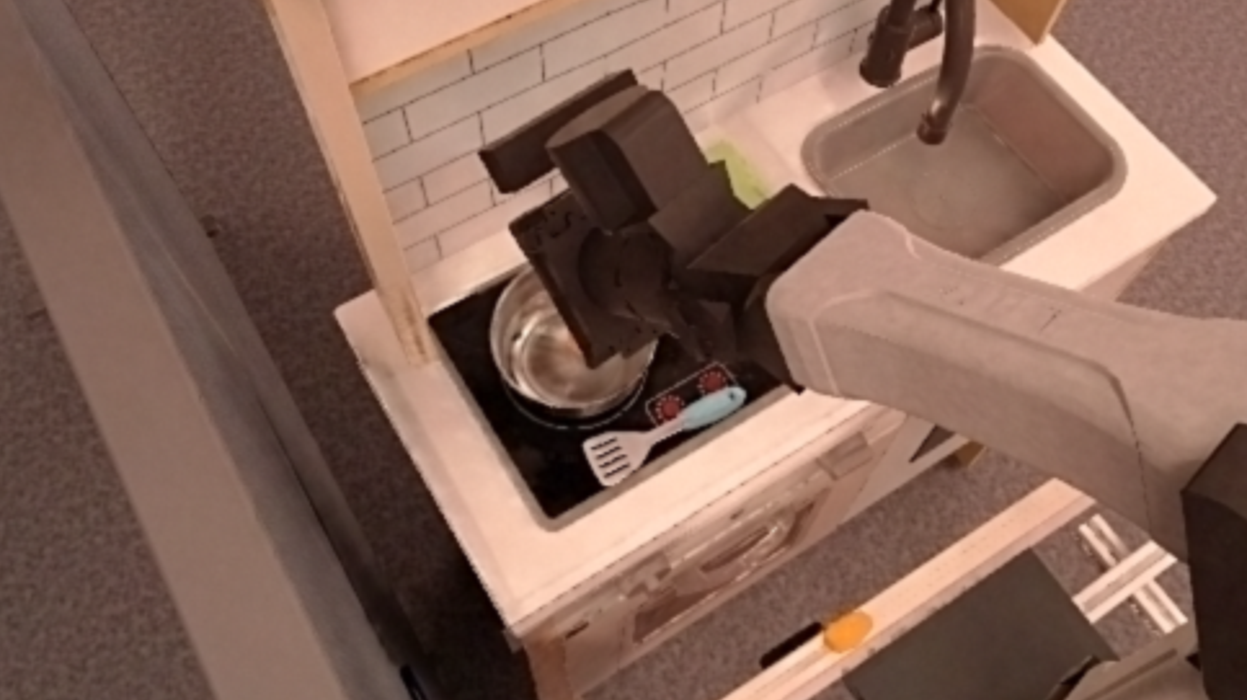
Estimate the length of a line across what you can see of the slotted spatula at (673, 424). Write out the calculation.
Actual span: about 12.3 cm
Endpoints: (591, 466), (743, 390)
Span in pixels = sqrt((743 - 591)^2 + (466 - 390)^2) = 170 px
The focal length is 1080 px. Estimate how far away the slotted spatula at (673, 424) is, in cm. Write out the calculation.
Distance = focal length * actual span / span in pixels = 1080 * 12.3 / 170 = 78.1 cm
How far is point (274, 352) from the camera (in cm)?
149.0
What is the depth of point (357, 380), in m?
1.48
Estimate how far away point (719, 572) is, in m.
0.87
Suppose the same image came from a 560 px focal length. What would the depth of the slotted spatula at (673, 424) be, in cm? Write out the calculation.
Distance = focal length * actual span / span in pixels = 560 * 12.3 / 170 = 40.5 cm
